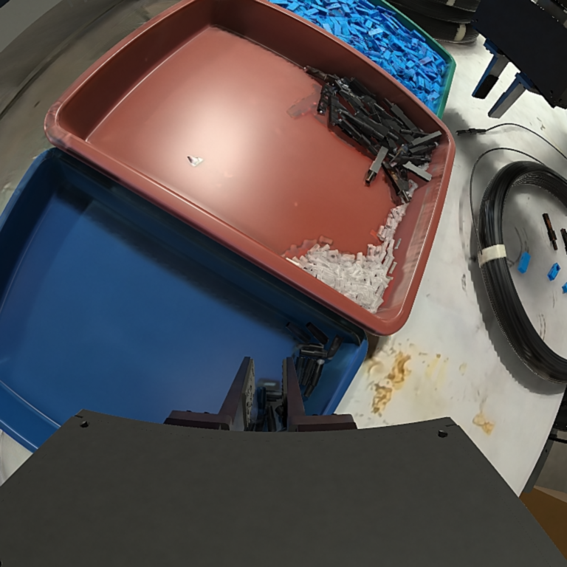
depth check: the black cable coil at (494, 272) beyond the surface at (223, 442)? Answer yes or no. yes
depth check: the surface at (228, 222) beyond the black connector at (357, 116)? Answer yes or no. no
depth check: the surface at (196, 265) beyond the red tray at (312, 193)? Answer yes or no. no
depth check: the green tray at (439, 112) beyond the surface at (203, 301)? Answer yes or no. yes
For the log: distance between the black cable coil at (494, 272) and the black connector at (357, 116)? They're about 219 millimeters apart.
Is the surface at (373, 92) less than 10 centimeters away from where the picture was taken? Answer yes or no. no
